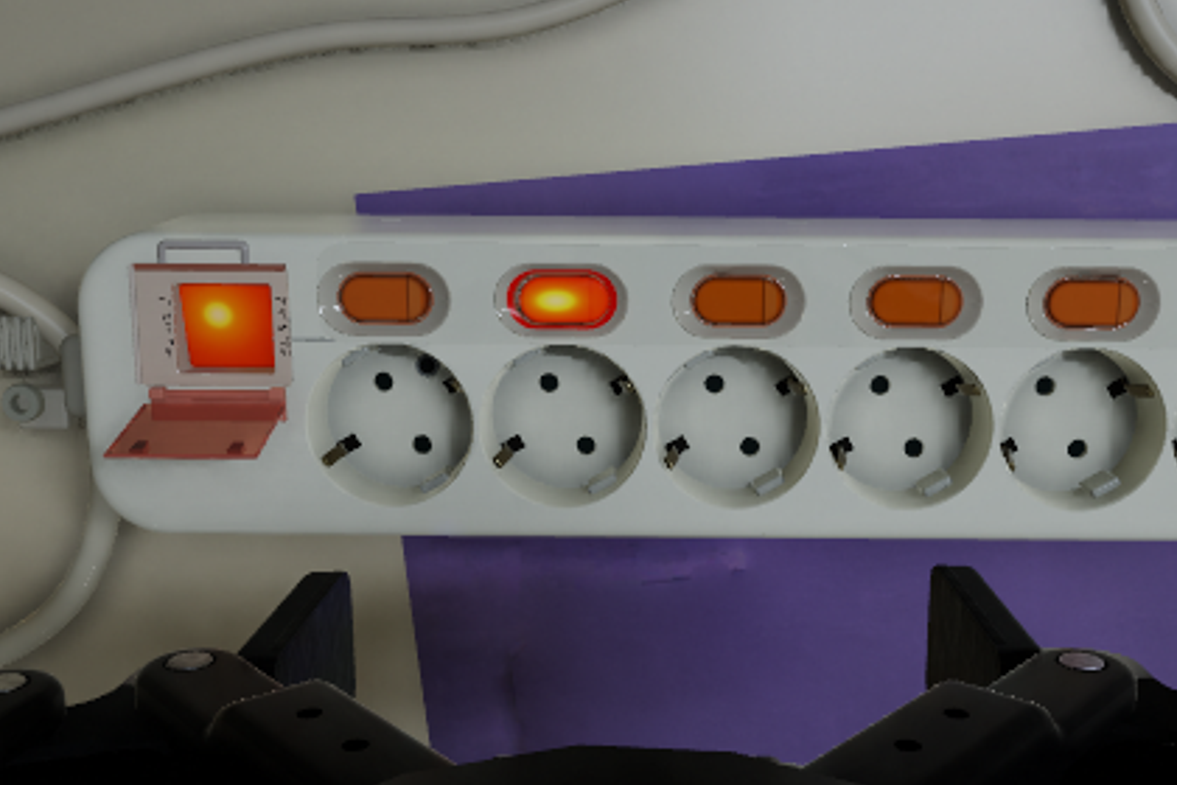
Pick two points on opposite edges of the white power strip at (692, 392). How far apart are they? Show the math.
Actual size ≈ 8.0 cm
Endpoints: (692, 538), (694, 216)
Size in the image = √((694 − 692)² + (538 − 216)²) = 322 px
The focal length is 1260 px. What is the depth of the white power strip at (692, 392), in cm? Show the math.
Depth = focal length × actual size ÷ size in the image = 1260 × 8.0 ÷ 322 = 31.3 cm
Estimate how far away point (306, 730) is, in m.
0.115
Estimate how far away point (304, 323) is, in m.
0.298
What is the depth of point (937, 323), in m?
0.296
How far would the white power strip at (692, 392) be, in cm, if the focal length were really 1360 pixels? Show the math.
Depth = focal length × actual size ÷ size in the image = 1360 × 8.0 ÷ 322 = 33.8 cm
